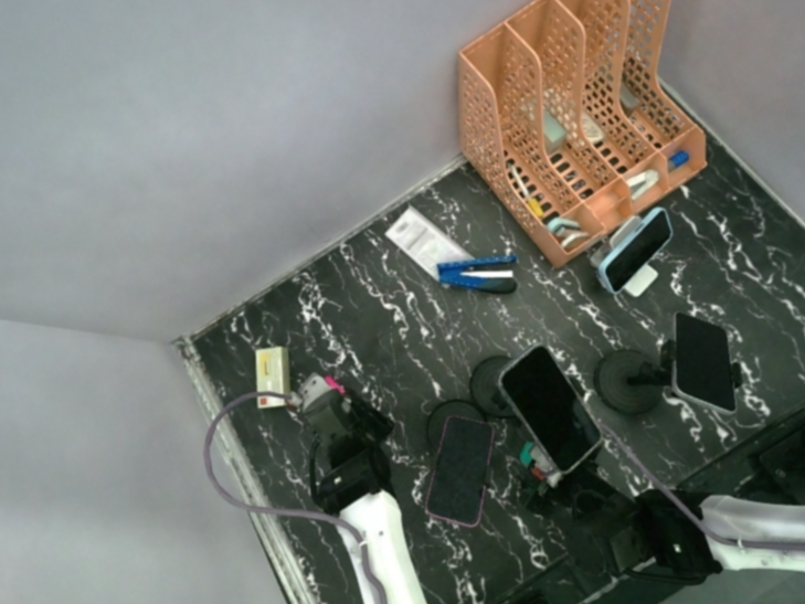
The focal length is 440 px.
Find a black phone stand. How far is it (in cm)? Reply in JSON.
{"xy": [634, 381], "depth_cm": 72.4}
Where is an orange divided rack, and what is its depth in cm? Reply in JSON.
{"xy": [487, 74], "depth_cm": 74.3}
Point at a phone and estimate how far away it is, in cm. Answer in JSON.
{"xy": [467, 477], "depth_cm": 59.6}
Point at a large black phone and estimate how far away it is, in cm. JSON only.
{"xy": [555, 415], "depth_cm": 51.0}
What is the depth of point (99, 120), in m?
0.43
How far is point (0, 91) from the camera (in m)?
0.36
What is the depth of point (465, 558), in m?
0.76
